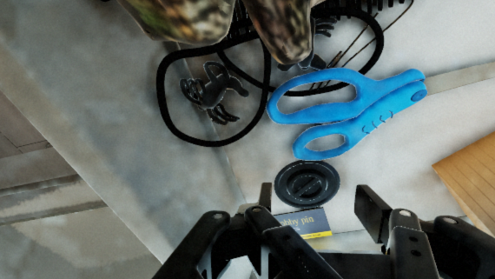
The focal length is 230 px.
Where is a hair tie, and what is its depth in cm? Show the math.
Position in the image: (215, 48)
Endpoints: (159, 108), (270, 80)
Apparent size = √((270 − 159)² + (108 − 80)²) = 114 px
True size ≈ 5.9 cm
Distance from the camera = focal length × true size ÷ apparent size = 230 × 5.9 ÷ 114 = 11.9 cm
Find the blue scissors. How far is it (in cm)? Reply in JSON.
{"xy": [370, 100], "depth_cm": 13.3}
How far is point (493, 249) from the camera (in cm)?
9.0
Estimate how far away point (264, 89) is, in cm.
13.1
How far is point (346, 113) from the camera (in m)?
0.138
